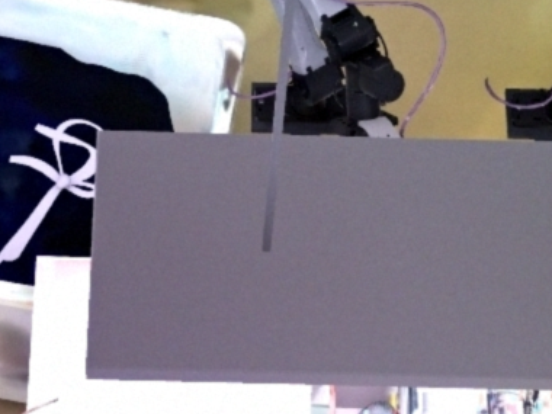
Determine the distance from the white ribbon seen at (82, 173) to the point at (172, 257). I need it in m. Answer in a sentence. The distance separating the white ribbon seen at (82, 173) and the point at (172, 257) is roughly 2.16 m.
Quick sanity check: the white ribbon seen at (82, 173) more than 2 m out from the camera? Yes
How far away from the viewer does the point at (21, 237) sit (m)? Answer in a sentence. The depth of the point at (21, 237) is 4.09 m.
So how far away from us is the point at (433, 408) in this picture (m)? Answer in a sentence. In camera coordinates, the point at (433, 408) has a depth of 3.44 m.
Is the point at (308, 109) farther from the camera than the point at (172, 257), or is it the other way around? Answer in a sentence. Comparing the point at (172, 257) and the point at (308, 109), the more distant object is the point at (308, 109).
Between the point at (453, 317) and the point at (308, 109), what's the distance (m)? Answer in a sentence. The direct distance between the point at (453, 317) and the point at (308, 109) works out to 1.87 m.
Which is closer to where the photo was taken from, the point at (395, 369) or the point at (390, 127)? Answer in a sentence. Out of the point at (395, 369) and the point at (390, 127), closest to the camera is the point at (395, 369).
